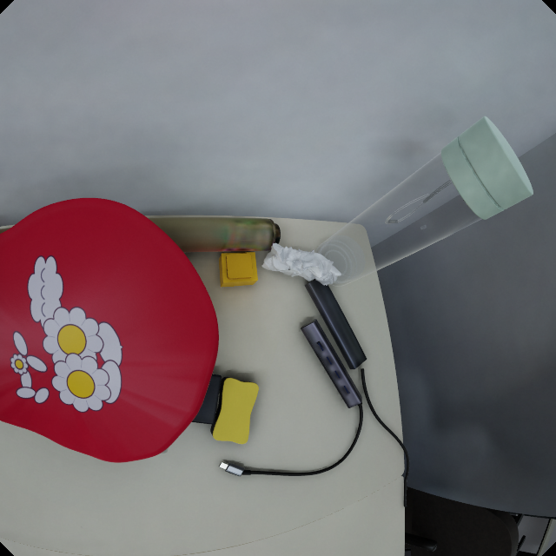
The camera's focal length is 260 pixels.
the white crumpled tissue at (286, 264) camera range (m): 0.294
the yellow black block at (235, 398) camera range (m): 0.236
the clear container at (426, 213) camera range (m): 0.181
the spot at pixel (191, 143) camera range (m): 0.200
